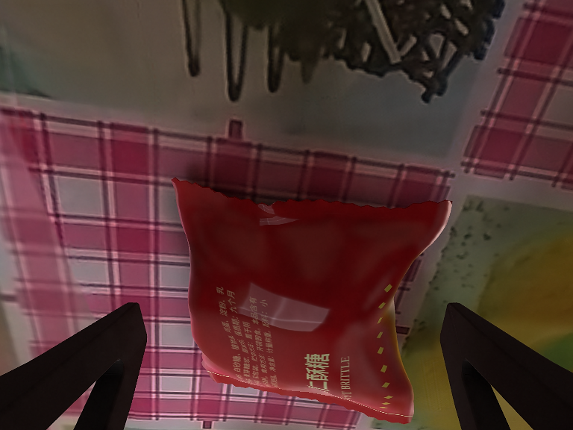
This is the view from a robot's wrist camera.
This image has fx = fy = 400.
Looking through the camera, the red snack pack at (321,260) is about 9.8 cm away.
Of the point at (153,360) and the point at (81,210), the one farther from the camera is the point at (153,360).
Relative to the point at (80,391), the point at (68,142) is further back by 2.4 cm.
Between the point at (387,94) and the red snack pack at (321,260), the distance is 4.6 cm.
From where the picture was taken, the point at (24,235) is about 11.8 cm away.
